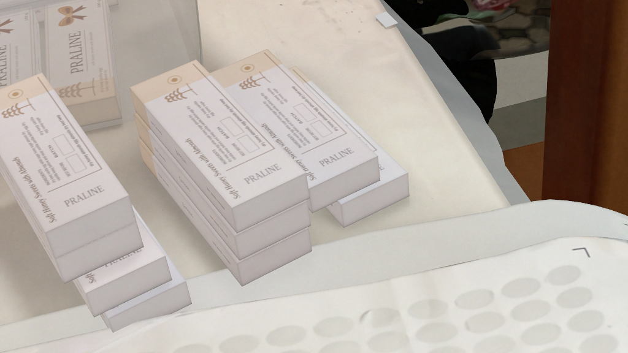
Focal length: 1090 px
Going straight from the point at (x=451, y=292) to the white box at (x=51, y=184) covers 0.246 m.
The actual distance between the point at (x=287, y=73) and the point at (x=589, y=297) is close to 0.270 m.
Of the two, the point at (x=287, y=73) and the white box at (x=51, y=184), the farther is the point at (x=287, y=73).
Looking through the camera, the point at (x=451, y=292) is about 0.652 m away.
Of the point at (x=465, y=217) and the point at (x=599, y=29), the camera is farther from the point at (x=599, y=29).
In camera coordinates, the point at (x=379, y=199) has a depth of 0.718 m.
Looking at the point at (x=589, y=297) and the point at (x=606, y=144), what sits nearer the lens is the point at (x=589, y=297).
The distance from the point at (x=606, y=144) to the point at (x=599, y=29) is 0.122 m.
